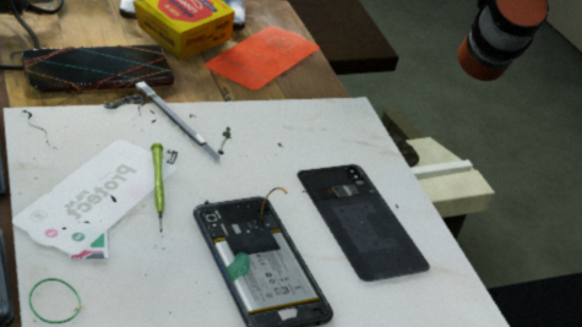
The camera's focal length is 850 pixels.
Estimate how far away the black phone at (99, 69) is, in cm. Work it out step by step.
Actual span ≈ 16.2 cm
Endpoints: (24, 71), (170, 68)
Span in pixels = √((170 - 24)² + (71 - 68)²) = 146 px
Distance from the camera = focal length · actual span / span in pixels = 850 · 16.2 / 146 = 94.3 cm
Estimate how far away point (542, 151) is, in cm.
235.4
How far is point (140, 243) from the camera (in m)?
0.752
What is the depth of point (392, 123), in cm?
188.4
